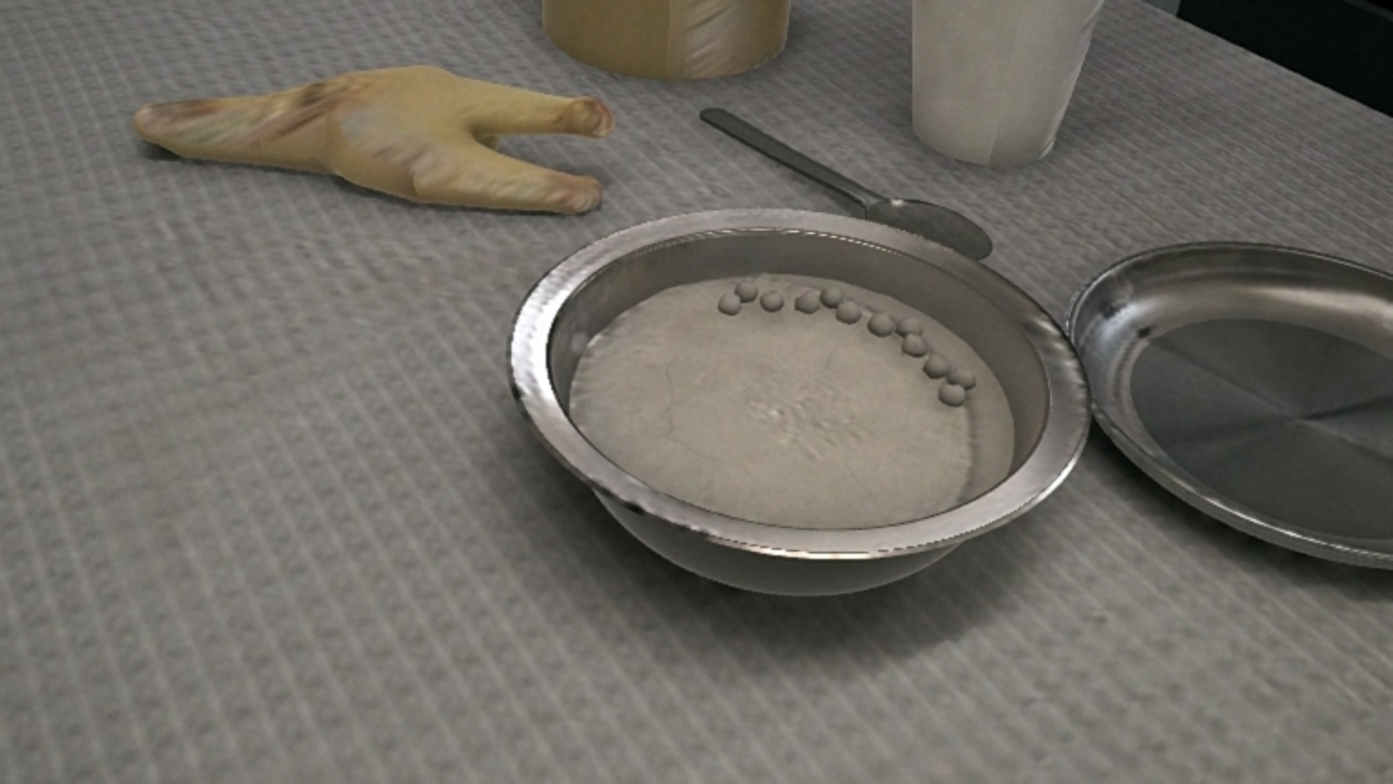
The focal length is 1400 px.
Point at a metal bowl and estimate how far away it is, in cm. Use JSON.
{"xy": [624, 271], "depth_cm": 36.7}
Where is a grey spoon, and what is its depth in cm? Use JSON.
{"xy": [924, 213], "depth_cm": 45.8}
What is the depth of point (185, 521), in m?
0.332
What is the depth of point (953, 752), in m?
0.293
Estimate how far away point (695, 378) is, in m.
0.348
